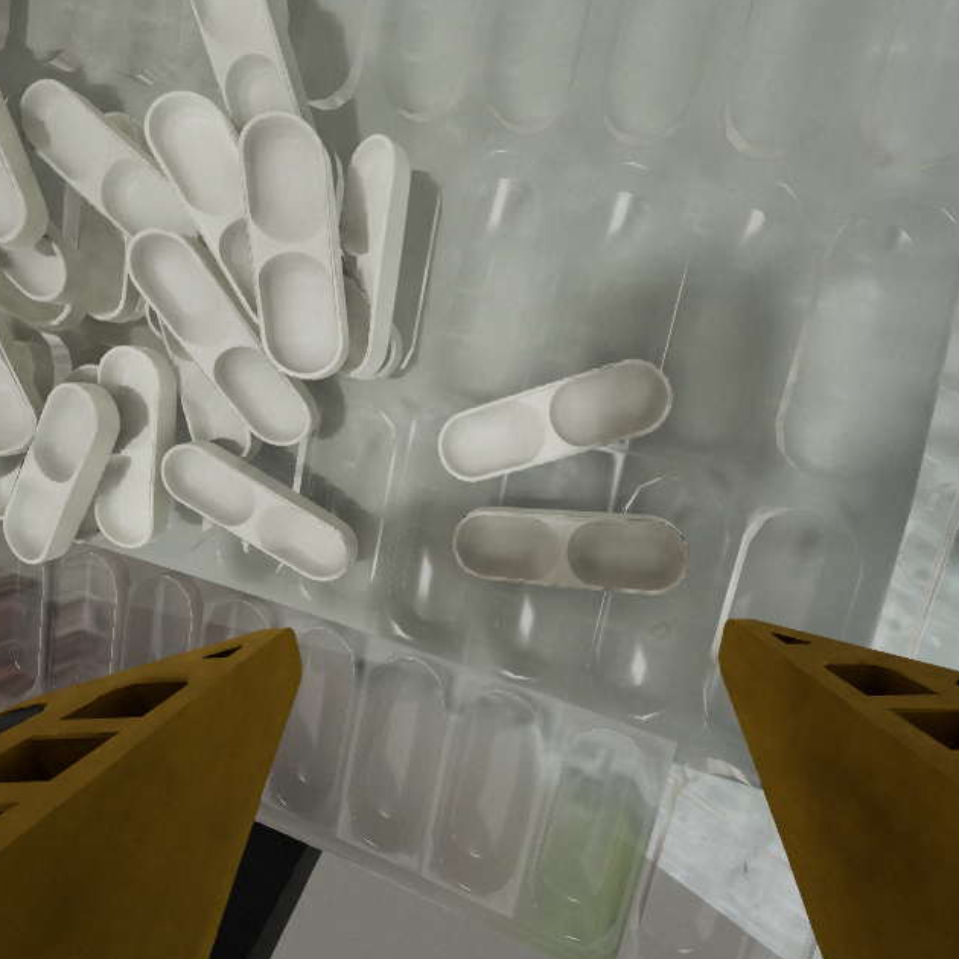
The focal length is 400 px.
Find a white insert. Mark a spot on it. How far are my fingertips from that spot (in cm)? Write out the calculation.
Where the fingertips would meet: pixel (513, 640), depth: about 8.8 cm
White insert: pixel (618, 568), depth: about 10.8 cm
Forward = object depth - fingertip depth = 10.8 - 8.8 = 2.0 cm
Right of the fingertips: about 2.8 cm
Down from the fingertips: about -0.9 cm
Distance = sqrt(forward^2 + right^2 + down^2) = sqrt(2.0^2 + 2.8^2 + (-0.9)^2) = 3.6 cm
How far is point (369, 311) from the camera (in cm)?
11.3
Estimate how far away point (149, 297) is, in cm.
10.6
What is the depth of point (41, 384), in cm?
13.8
